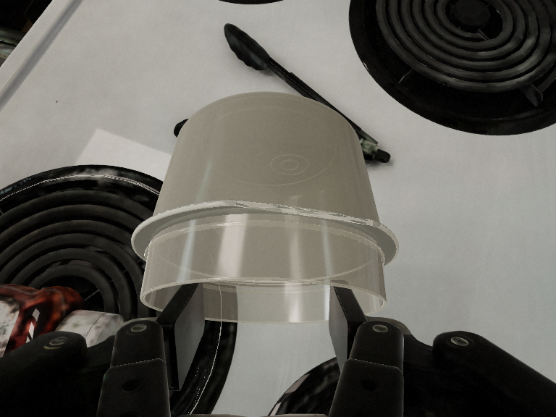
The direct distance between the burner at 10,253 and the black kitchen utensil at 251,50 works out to 24.9cm.
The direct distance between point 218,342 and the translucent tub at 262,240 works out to 18.5cm.
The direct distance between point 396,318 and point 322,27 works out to 27.7cm.
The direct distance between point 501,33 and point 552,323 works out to 26.3cm.
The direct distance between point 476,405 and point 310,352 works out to 18.0cm.
